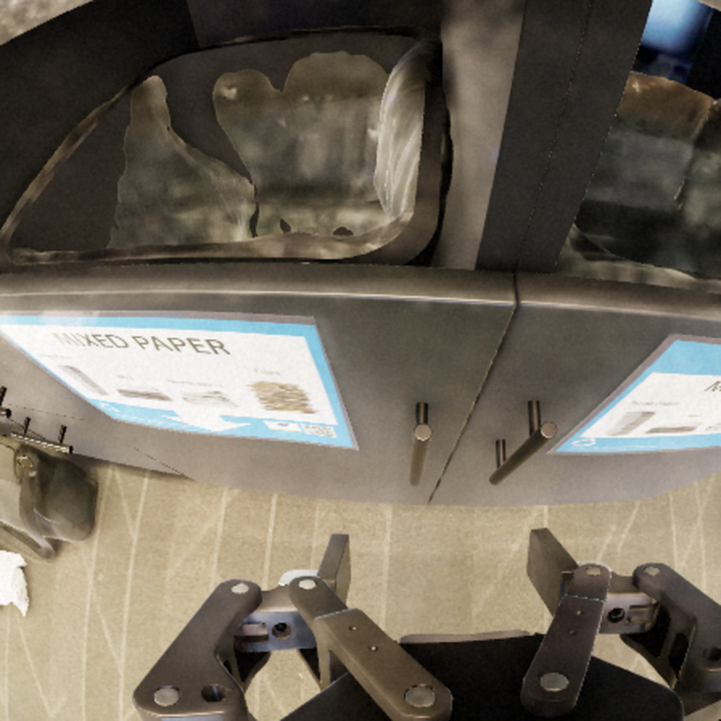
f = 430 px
Range to the dark bag at (12, 478)?
Answer:
62.0cm
camera distance: the mixed paper cabinet door at (293, 353) less than the spot at (176, 37)?
Answer:
yes
What's the distance from my viewpoint to the spot at (499, 124)?
Answer:
13.7cm
Depth reading at the spot at (171, 103)?
Answer:
46.8cm
For the spot at (688, 660) and the spot at (678, 309), which is farther from the camera?
Answer:
the spot at (678, 309)
